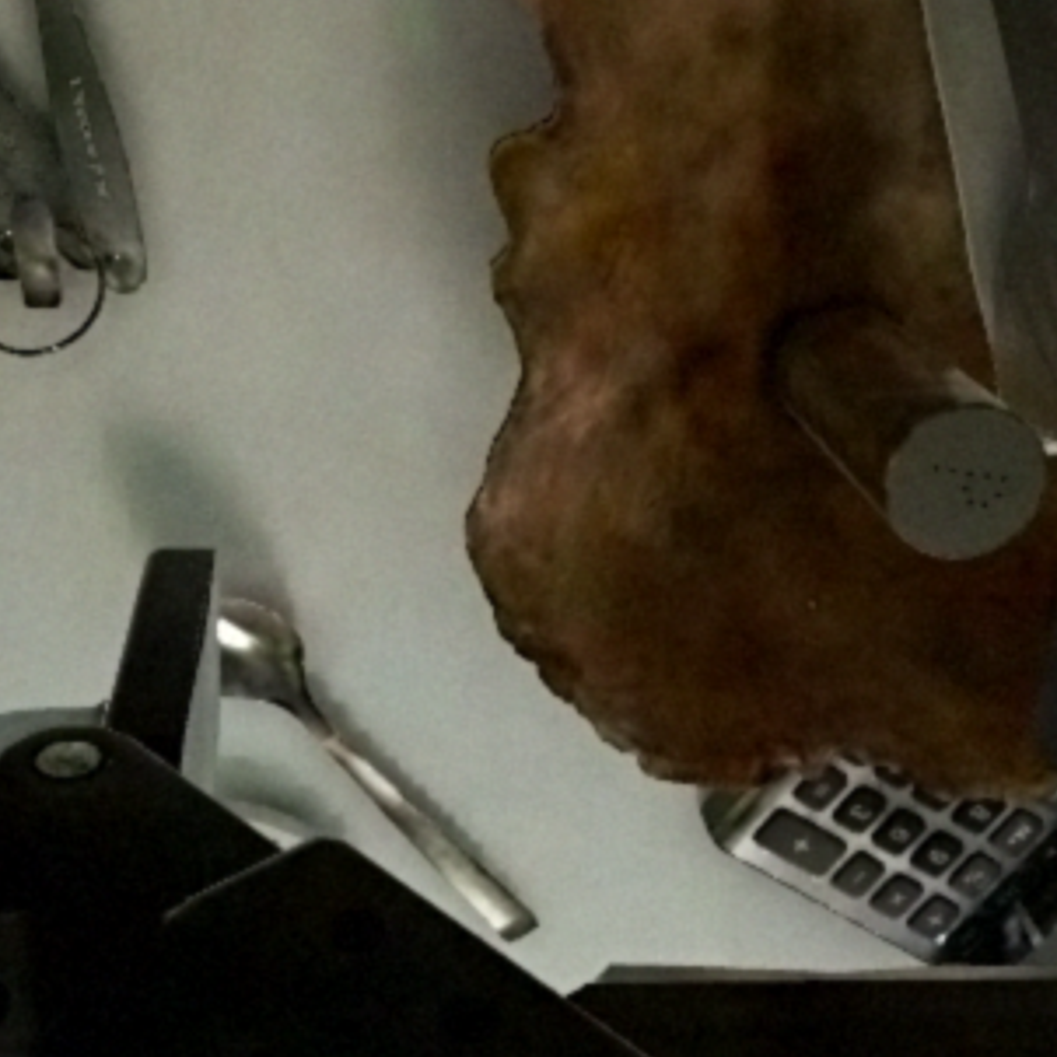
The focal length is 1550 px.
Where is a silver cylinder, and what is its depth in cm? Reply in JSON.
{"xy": [831, 365], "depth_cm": 34.7}
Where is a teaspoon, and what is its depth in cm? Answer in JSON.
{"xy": [253, 642], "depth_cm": 41.8}
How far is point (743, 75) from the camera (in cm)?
34.5
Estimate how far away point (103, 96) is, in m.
0.352
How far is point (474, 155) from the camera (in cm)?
36.9
